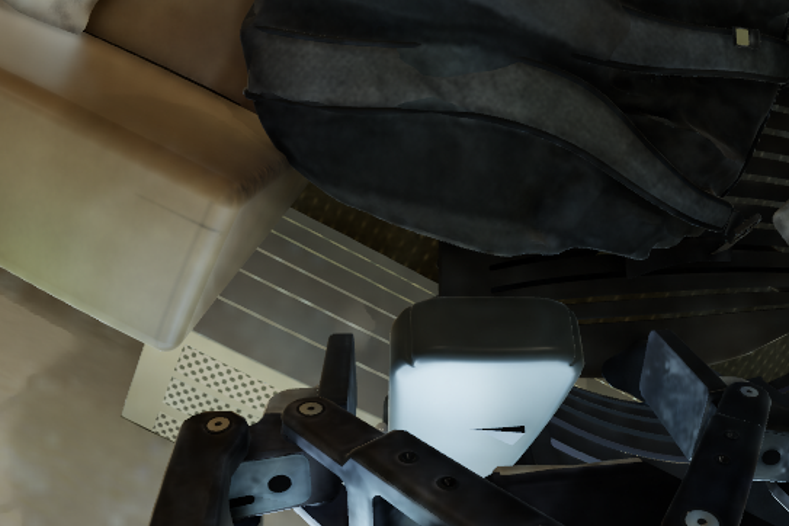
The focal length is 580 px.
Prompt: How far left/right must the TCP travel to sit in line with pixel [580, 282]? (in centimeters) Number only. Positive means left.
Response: -15.3

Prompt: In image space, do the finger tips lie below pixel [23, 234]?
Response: yes

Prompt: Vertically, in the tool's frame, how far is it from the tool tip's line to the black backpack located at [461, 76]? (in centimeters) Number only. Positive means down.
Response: -8.4

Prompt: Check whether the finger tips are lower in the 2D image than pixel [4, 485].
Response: no

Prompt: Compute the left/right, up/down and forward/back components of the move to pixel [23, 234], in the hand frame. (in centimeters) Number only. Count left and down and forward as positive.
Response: 23.2, -1.2, 10.9

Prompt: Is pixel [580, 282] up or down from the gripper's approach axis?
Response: down

